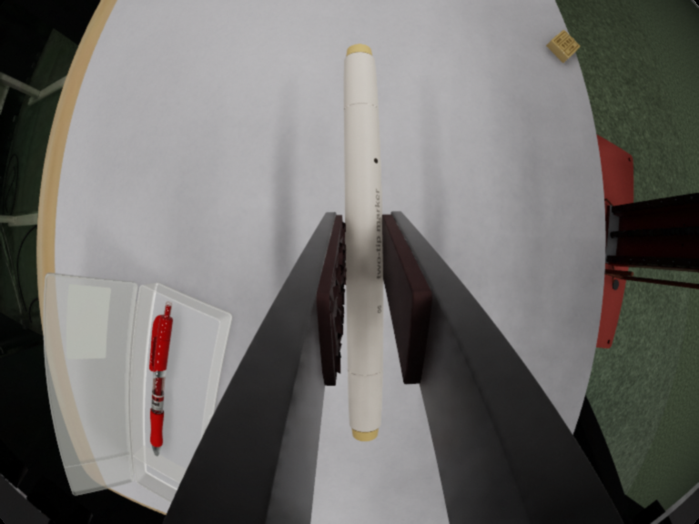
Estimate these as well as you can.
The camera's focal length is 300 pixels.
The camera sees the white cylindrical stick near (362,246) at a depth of 0.090 meters.
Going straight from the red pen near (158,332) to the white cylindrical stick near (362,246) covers 0.174 meters.
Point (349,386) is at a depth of 0.094 meters.
